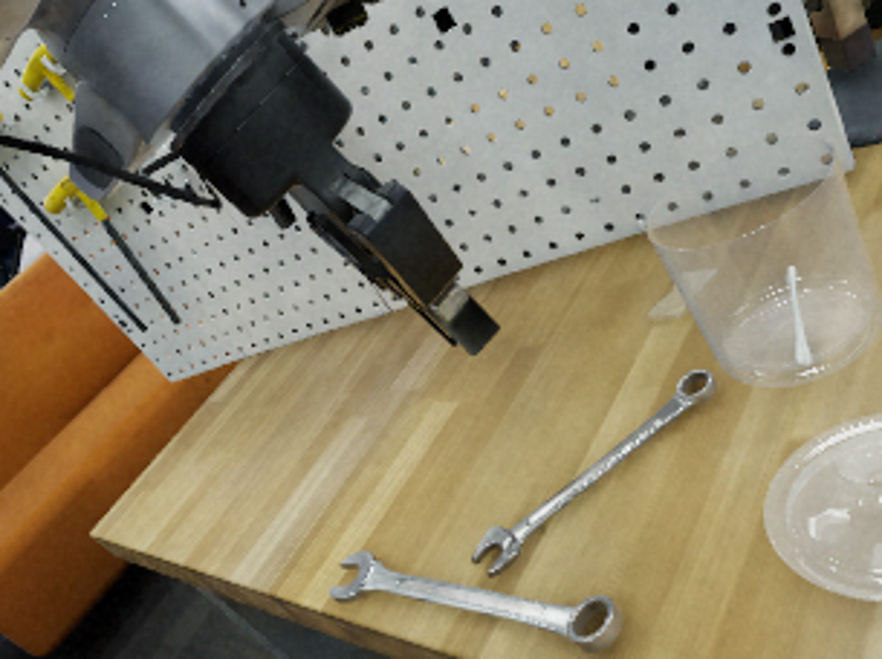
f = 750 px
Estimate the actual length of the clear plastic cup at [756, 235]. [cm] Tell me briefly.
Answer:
Around 12.4cm, longest side.
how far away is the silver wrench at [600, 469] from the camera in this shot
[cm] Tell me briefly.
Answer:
Roughly 40.9cm.
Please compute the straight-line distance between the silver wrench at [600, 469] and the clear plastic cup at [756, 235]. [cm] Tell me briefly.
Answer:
14.5cm or so.
